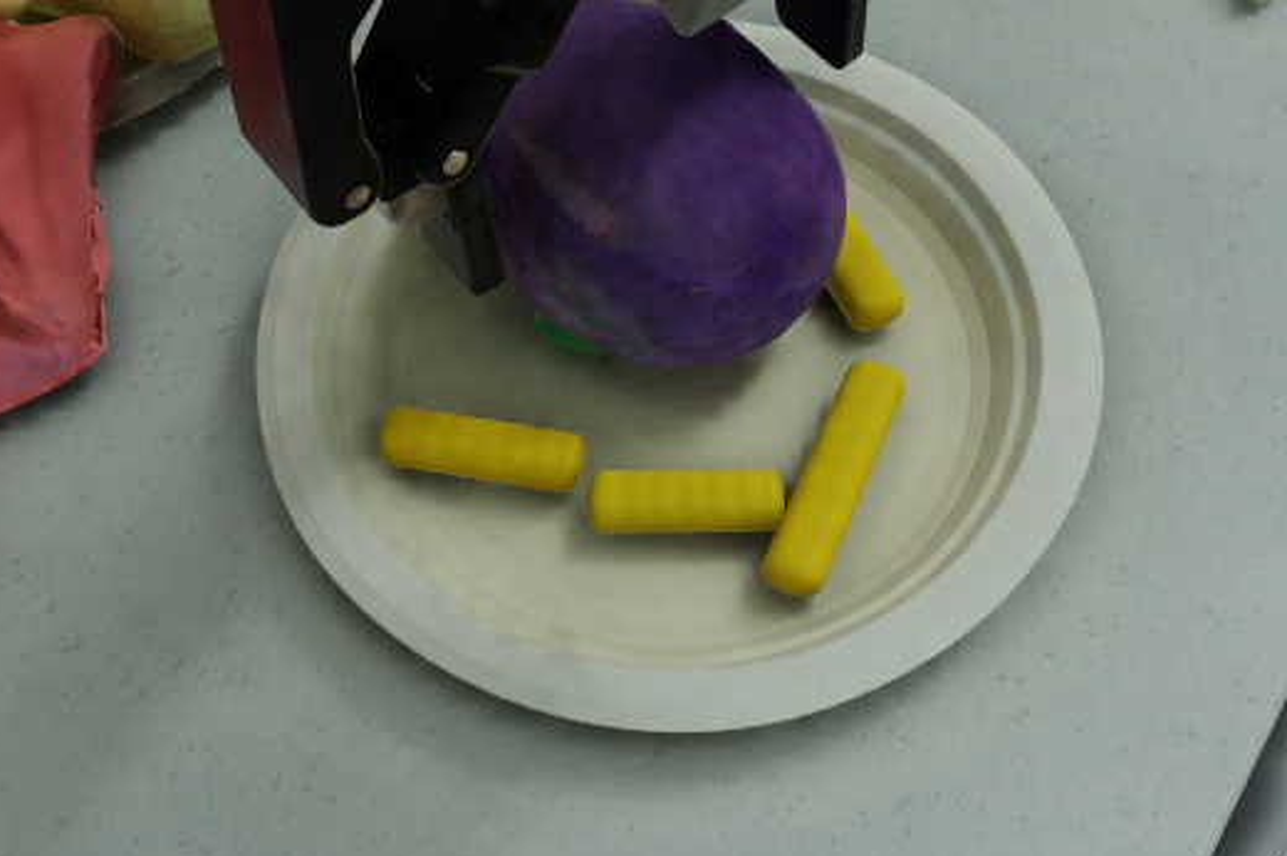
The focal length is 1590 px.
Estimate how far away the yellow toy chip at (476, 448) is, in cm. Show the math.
Physical span: about 4.3 cm
Edges: (378, 433), (583, 465)
Apparent span = sqrt((583 - 378)^2 + (465 - 433)^2) = 207 px
Depth = focal length * physical span / apparent span = 1590 * 4.3 / 207 = 33.0 cm
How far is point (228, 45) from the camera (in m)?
0.251
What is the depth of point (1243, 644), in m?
0.303
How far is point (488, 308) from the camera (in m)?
0.354
